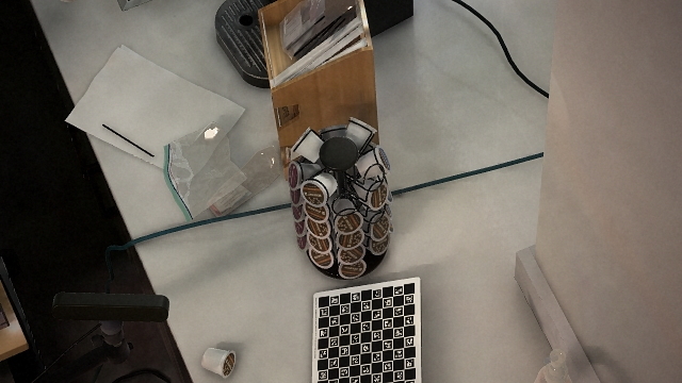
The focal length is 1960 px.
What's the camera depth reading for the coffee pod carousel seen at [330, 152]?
320 cm.
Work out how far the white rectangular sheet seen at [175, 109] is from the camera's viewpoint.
364 cm.
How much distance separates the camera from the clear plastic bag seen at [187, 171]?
356 cm.
